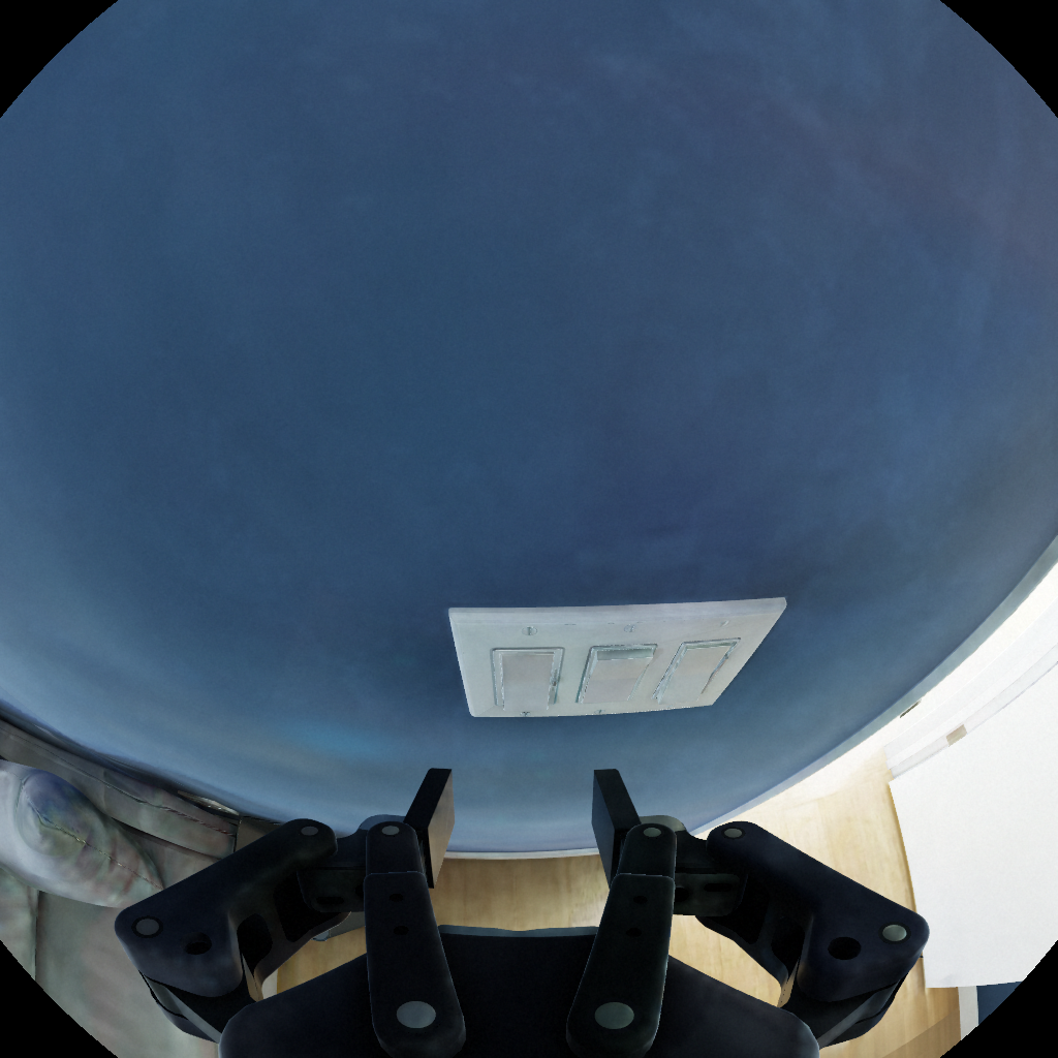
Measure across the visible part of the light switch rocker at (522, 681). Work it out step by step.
Physical span ~ 2.5 cm
Opposite edges: (502, 681), (550, 681)
Span in pixels = 550 - 502 = 48 px
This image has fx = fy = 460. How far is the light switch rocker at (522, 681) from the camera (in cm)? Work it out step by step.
Distance = focal length * physical span / span in pixels = 460 * 2.5 / 48 = 24.0 cm
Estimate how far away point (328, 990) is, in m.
0.039
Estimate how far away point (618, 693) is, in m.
0.248
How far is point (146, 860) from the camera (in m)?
0.558
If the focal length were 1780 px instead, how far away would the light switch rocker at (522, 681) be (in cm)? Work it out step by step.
Distance = focal length * physical span / span in pixels = 1780 * 2.5 / 48 = 92.7 cm
